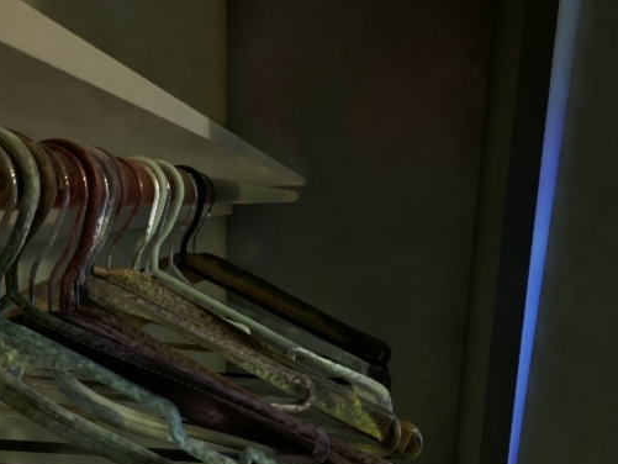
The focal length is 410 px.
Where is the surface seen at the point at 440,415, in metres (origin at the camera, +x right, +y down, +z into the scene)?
(0.388, 0.593, 1.412)

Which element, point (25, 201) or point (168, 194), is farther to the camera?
point (168, 194)

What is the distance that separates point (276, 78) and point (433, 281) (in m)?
0.80

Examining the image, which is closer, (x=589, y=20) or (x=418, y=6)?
(x=589, y=20)

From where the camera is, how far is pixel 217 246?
4.324 feet

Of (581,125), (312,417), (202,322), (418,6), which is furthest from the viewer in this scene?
(312,417)

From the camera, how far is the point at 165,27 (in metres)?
0.89

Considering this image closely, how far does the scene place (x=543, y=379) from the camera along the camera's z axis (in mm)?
894

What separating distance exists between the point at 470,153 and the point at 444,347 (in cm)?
58.5

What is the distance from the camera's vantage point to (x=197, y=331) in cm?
26.5

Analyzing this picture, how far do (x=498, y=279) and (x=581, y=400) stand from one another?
0.42 metres

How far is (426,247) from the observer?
4.536 feet

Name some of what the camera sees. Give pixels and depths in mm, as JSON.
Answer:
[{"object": "grey-green hanger", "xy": [8, 347], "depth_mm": 175}, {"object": "reddish-brown hanger", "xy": [74, 261], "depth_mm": 225}, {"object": "white hanger", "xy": [358, 384], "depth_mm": 332}]

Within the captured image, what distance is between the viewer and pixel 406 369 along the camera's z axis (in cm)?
141.0

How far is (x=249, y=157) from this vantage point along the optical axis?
1.869 ft

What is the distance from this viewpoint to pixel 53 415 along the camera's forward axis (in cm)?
16.9

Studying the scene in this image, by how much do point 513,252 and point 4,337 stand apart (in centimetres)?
115.0

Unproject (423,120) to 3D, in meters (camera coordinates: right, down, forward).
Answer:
(0.299, -0.317, 1.360)
